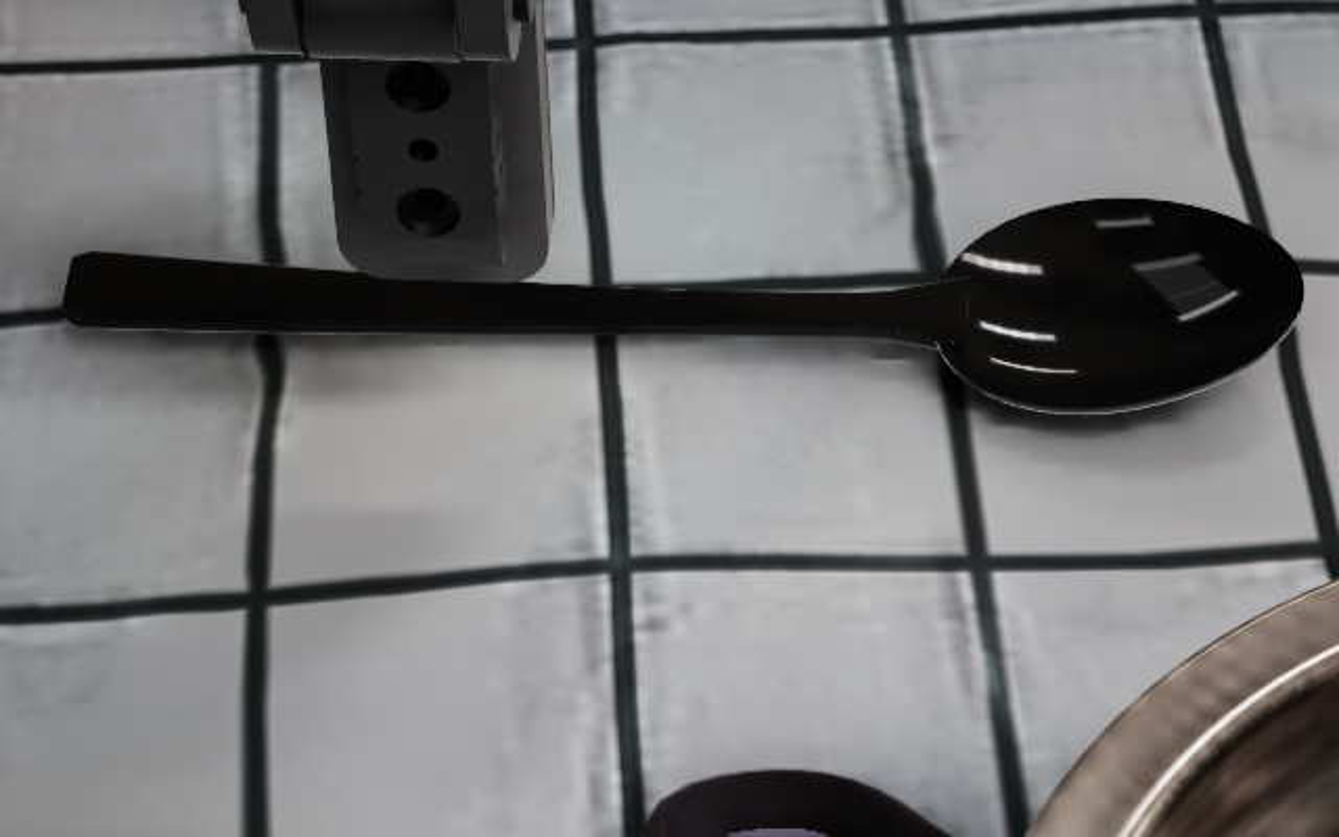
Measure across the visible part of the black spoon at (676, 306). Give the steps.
Actual size ≈ 13.8 cm
Opposite edges: (62, 306), (1303, 306)
Size in the image = 1303 - 62 = 1241 px
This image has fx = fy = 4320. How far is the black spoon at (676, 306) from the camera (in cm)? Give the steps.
Distance = focal length * actual size / size in the image = 4320 * 13.8 / 1241 = 48.0 cm
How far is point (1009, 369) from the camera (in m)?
0.476
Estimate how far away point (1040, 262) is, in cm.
48.3
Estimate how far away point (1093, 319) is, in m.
0.481
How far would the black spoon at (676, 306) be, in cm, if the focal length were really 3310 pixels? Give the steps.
Distance = focal length * actual size / size in the image = 3310 * 13.8 / 1241 = 36.8 cm
